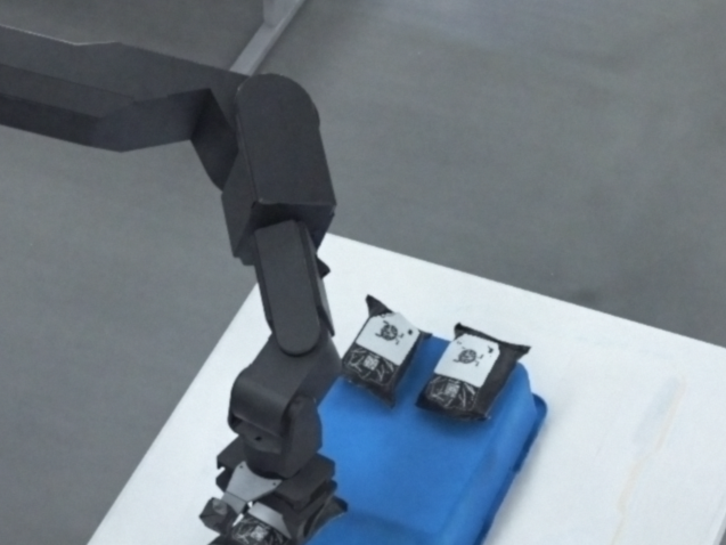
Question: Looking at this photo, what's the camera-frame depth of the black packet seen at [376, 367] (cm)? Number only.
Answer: 269

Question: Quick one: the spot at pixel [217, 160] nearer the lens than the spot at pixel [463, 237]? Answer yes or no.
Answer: Yes

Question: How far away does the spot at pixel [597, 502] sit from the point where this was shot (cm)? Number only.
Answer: 271

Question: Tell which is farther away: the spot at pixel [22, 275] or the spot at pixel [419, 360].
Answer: spot at pixel [22, 275]

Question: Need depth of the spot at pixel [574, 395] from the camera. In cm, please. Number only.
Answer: 282

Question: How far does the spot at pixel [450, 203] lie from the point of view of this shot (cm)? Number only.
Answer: 418

